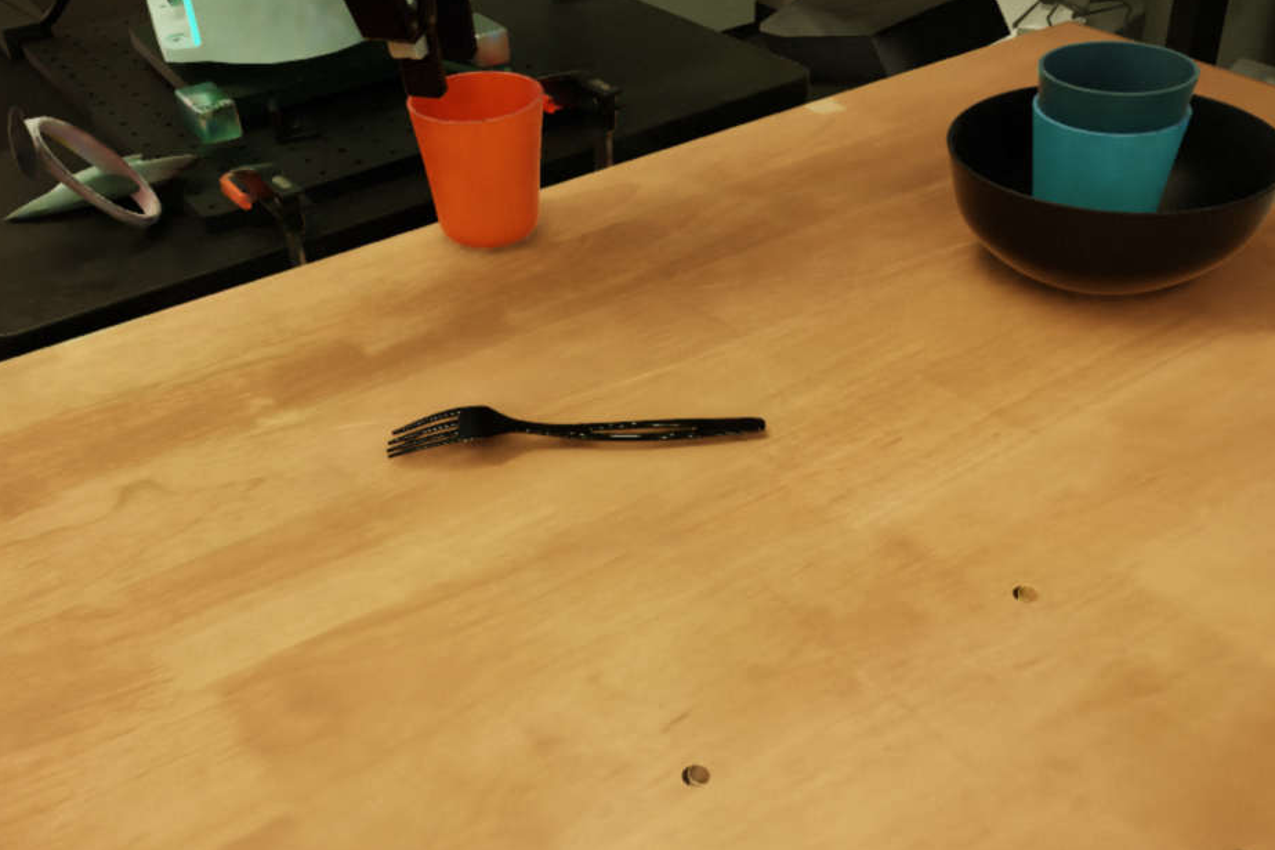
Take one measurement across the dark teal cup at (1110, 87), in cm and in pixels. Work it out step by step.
Physical span ≈ 7.3 cm
Edges: (1039, 87), (1194, 87)
Span in pixels = 1194 − 1039 = 155 px
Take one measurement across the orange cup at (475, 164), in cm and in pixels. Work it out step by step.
Physical span ≈ 10.6 cm
Edges: (475, 72), (475, 248)
Span in pixels = 248 − 72 = 176 px
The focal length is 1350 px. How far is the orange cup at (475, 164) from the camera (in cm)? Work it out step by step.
Depth = focal length × physical span ÷ span in pixels = 1350 × 10.6 ÷ 176 = 81.3 cm
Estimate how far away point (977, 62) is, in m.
0.990
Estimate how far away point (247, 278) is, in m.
0.818
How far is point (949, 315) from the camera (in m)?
0.706
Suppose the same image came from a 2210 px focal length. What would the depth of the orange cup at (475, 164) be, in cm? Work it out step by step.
Depth = focal length × physical span ÷ span in pixels = 2210 × 10.6 ÷ 176 = 133.1 cm
